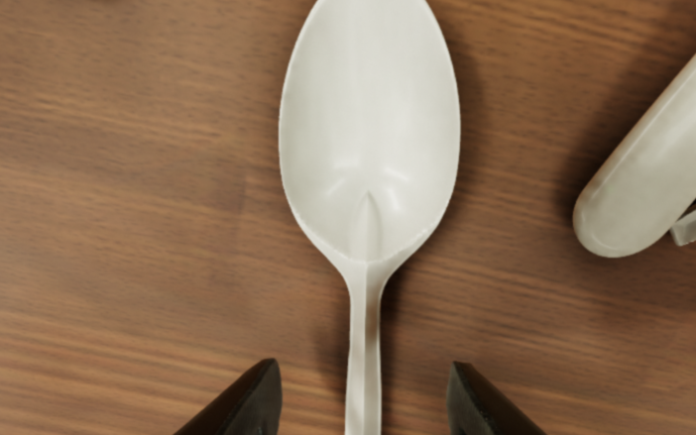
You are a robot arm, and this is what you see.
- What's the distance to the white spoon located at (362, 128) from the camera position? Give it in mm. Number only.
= 82
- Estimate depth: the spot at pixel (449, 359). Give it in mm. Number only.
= 109
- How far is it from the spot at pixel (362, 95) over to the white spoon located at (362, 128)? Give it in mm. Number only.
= 8
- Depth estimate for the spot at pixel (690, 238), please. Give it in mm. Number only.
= 87
